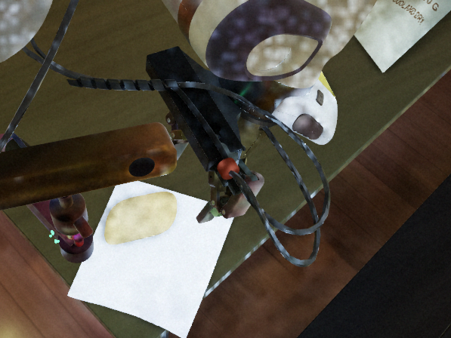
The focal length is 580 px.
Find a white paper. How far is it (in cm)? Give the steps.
Pixel: (155, 283)
Opposite edges: (95, 232), (210, 276)
Size in the image = √((210 − 95)² + (276 − 232)²) = 123 px
True size ≈ 16.2 cm
Distance from the camera = focal length × true size / size in the image = 580 × 16.2 / 123 = 76.4 cm
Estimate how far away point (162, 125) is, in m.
0.444
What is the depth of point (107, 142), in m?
0.426
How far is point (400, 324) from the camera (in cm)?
102.7
